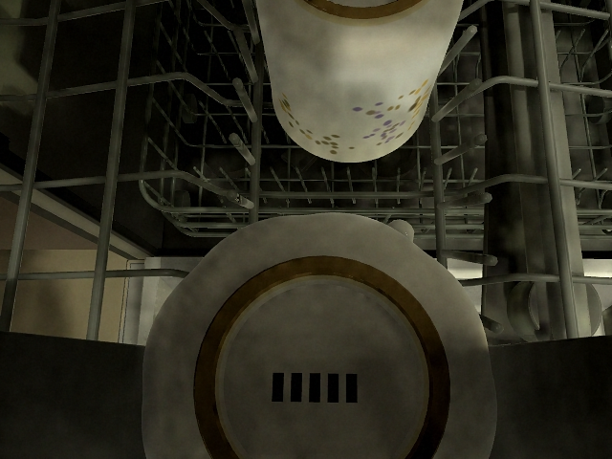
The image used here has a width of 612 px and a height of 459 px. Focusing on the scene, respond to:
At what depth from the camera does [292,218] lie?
9.1 cm

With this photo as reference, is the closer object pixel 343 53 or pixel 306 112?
pixel 343 53

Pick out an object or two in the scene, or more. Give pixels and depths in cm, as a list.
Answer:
- grey dishwasher rack (541, 202): 17.6 cm

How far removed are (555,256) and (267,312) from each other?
132 mm

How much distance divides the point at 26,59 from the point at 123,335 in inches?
11.80

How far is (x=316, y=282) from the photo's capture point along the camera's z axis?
8.1 centimetres

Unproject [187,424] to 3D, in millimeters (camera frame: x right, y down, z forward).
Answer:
(-19, 31, 75)

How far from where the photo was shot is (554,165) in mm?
168

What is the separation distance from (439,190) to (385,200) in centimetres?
38.3

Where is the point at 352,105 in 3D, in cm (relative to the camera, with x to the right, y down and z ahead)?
(1.4, -3.8, 14.5)

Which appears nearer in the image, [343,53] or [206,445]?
[206,445]

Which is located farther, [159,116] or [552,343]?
[159,116]

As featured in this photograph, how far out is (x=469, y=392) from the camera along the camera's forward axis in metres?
0.078

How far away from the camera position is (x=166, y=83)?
53.8cm

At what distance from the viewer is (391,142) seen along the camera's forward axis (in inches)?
7.02

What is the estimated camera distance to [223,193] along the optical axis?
0.185 metres

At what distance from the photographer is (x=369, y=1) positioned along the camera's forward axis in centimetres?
12.2

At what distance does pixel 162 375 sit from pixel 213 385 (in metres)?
0.011
